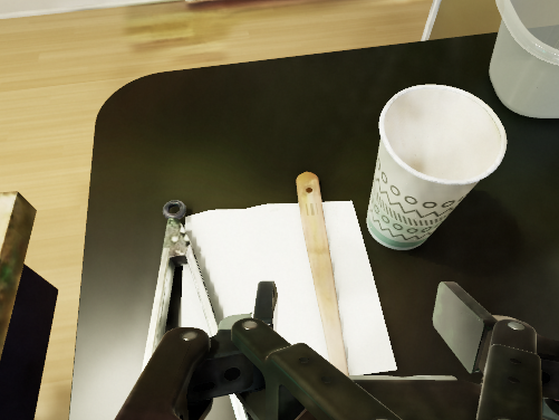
lateral delta fingertips to the empty translucent plastic container at <545, 73>
Roughly is fine.

right 0.22 m

Say the move that gets the fingers lined up with the wooden spoon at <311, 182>. Roughly is fine.

left 0.00 m and up 0.02 m

What is the Euclidean distance from the gripper fingertips to the surface at <427, 116>? Roughly is fine.

0.20 m

